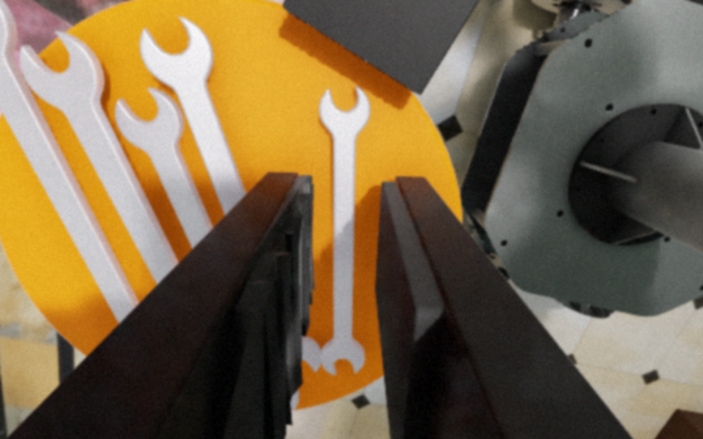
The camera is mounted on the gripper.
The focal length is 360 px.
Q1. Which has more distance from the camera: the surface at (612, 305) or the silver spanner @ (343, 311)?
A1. The surface at (612, 305).

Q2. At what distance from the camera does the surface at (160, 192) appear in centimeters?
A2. 8.4 centimetres.

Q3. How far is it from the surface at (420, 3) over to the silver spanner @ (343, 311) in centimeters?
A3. 7.1 centimetres.

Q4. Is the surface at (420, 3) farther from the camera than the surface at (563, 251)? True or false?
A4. False.

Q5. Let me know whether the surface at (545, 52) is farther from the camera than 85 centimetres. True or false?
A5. False.

